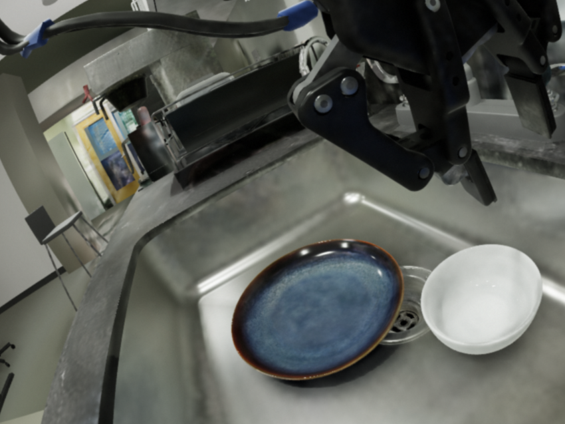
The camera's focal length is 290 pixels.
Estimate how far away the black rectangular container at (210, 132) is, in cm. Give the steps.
Real size ~ 16.8 cm
Opposite edges: (223, 76), (262, 150)
Size in pixels = sqrt((262 - 223)**2 + (150 - 76)**2) = 84 px
Distance from the camera = focal length * real size / size in pixels = 290 * 16.8 / 84 = 58.0 cm
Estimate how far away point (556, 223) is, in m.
0.195
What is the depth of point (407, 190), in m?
0.410
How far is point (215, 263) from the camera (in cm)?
49.0
